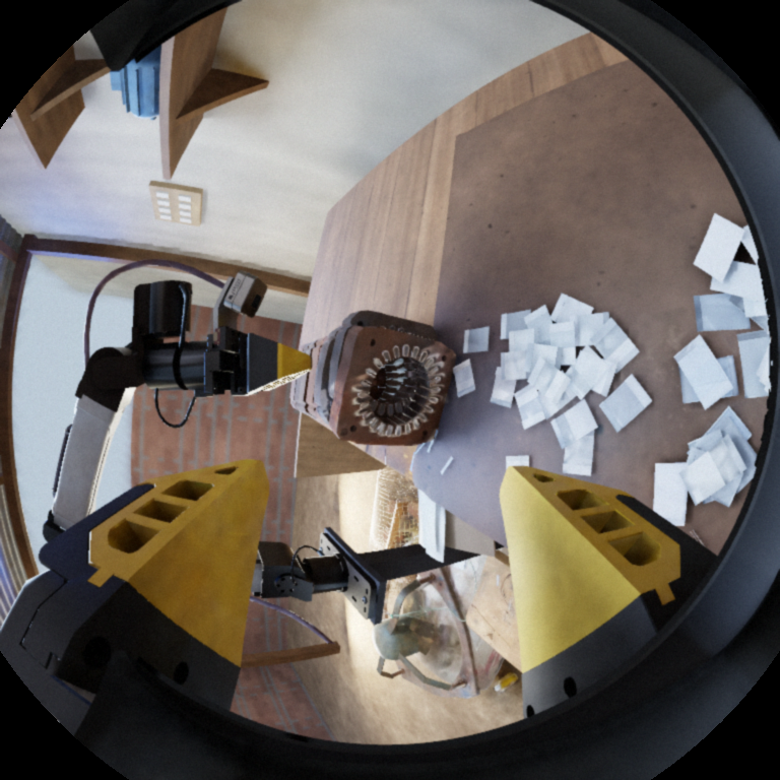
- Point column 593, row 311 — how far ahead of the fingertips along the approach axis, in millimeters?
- 152 mm
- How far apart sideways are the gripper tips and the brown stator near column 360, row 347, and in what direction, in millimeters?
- left by 25 mm
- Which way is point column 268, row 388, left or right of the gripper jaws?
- left
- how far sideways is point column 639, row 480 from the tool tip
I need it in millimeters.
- right by 177 mm
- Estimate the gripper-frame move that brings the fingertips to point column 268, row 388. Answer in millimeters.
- left by 129 mm, down by 96 mm and forward by 220 mm
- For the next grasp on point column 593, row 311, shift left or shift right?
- right
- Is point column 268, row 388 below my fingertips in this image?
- no
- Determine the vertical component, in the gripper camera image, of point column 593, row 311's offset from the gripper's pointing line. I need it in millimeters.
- up by 15 mm
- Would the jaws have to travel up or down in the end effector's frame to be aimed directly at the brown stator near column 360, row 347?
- down
